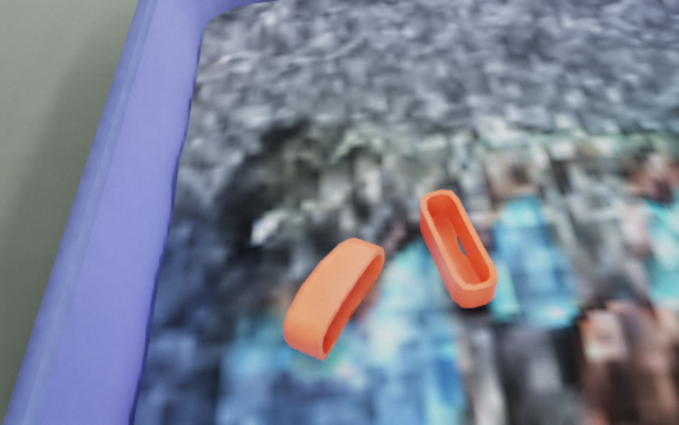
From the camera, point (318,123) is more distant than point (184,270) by 0.04 m.
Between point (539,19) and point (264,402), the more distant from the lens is point (539,19).
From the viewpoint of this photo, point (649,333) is 0.16 m away.
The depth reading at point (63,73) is 0.28 m.
